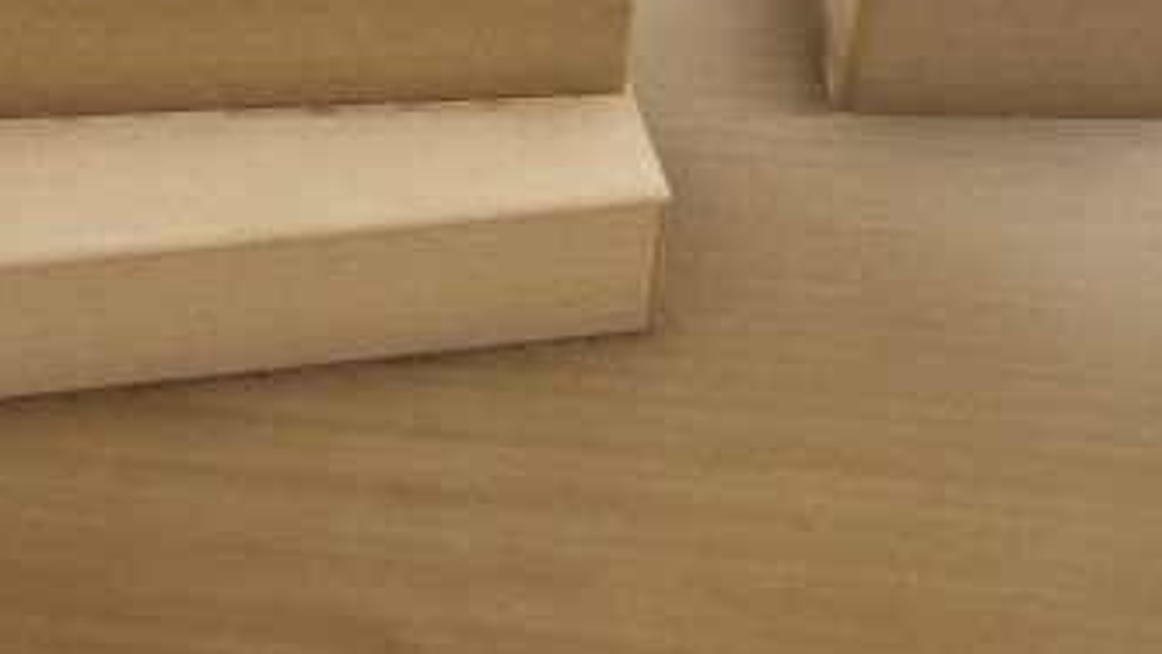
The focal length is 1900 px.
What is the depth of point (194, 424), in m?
0.139
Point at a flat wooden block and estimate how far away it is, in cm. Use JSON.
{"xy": [50, 302], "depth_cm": 13.5}
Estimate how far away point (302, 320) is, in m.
0.139
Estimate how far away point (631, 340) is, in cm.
14.4
